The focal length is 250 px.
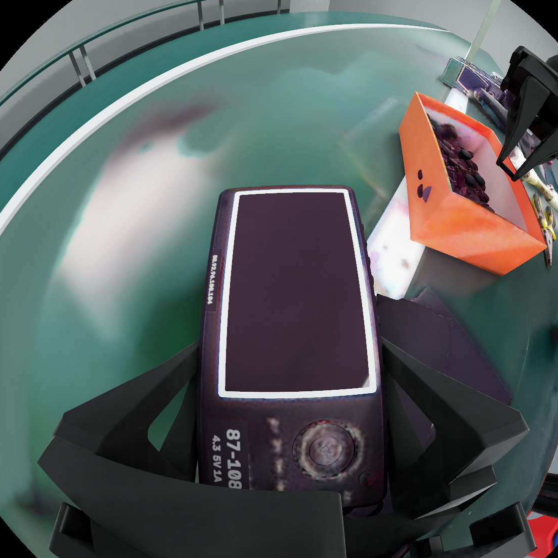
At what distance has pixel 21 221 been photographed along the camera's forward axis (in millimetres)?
209

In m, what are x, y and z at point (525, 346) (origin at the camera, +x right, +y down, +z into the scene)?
(0.242, 0.062, 0.156)

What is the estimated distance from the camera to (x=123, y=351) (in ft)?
0.518

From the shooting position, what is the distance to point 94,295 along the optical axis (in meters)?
0.174

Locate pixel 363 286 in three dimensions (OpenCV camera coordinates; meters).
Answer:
(0.036, 0.003, 0.104)

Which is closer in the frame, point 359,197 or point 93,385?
point 93,385

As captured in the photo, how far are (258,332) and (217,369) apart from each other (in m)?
0.022

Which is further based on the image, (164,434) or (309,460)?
(164,434)

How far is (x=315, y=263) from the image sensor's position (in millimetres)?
109

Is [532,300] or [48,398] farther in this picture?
[532,300]

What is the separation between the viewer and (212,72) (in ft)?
1.098

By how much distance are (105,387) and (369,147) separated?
1.127ft

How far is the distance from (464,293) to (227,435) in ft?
0.683

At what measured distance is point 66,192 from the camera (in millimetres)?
223

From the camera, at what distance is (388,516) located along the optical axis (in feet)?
0.170

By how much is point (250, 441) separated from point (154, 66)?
0.650 m

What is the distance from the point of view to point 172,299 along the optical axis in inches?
6.88

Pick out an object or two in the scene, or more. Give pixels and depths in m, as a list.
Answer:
- yellow handled pliers (544, 225): 0.209 m
